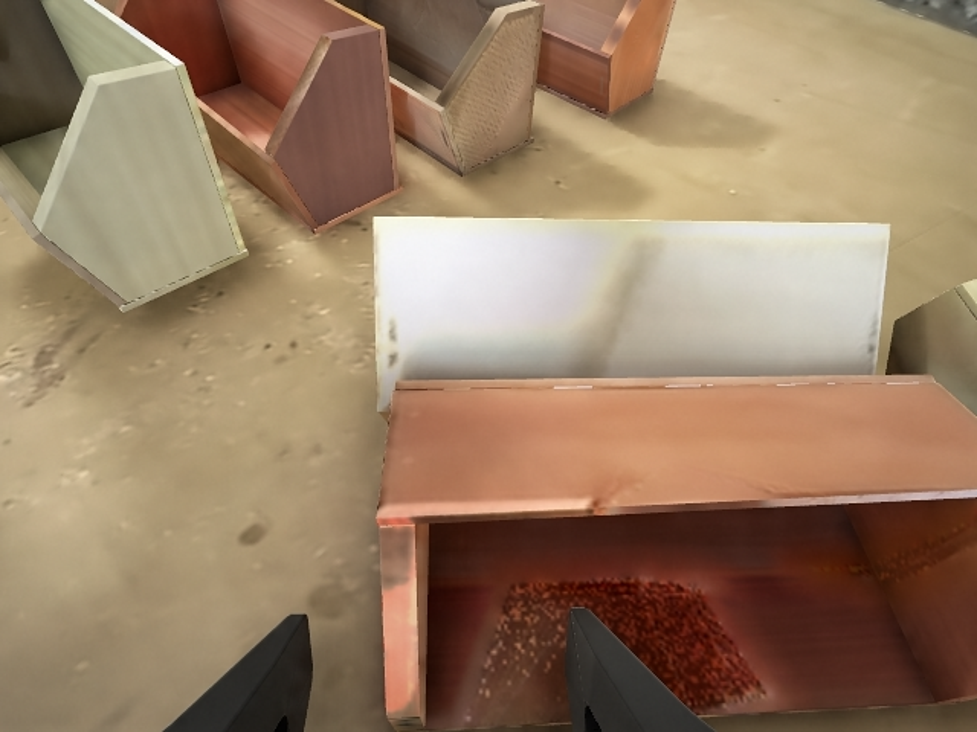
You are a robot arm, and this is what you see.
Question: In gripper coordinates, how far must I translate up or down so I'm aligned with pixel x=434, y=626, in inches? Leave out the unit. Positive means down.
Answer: 0.8

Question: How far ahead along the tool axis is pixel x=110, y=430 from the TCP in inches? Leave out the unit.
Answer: 2.8

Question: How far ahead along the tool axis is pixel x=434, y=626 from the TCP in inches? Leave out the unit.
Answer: 0.9

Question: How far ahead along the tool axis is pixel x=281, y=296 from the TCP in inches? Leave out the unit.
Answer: 4.6

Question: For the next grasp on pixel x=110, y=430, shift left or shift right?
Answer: left

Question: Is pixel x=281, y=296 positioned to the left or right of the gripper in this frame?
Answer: left

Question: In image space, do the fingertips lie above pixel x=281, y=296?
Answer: no

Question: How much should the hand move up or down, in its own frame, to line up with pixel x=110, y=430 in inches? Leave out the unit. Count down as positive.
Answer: -0.3

